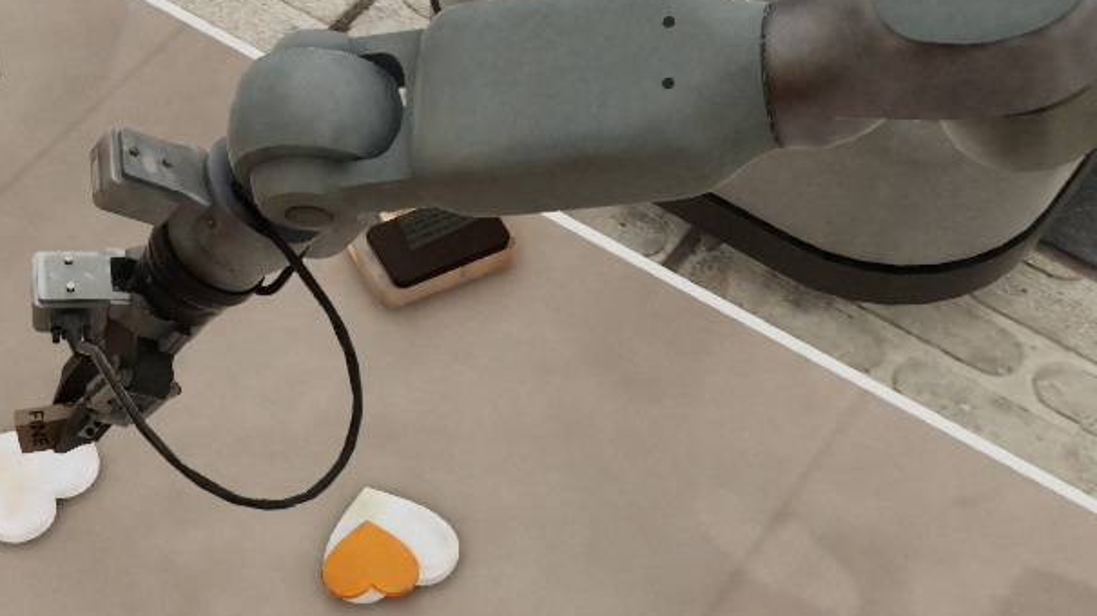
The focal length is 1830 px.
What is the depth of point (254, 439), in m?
1.22
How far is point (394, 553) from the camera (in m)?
1.16
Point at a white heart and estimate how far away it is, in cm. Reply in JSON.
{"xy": [372, 504], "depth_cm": 118.5}
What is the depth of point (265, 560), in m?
1.17
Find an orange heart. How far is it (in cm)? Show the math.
Location: (388, 571)
Edge pixels: (343, 597), (400, 541)
Size in pixels = sqrt((400 - 343)^2 + (597 - 541)^2) = 80 px
Real size ≈ 5.3 cm
Distance from the camera = focal length * real size / size in pixels = 1830 * 5.3 / 80 = 121.2 cm
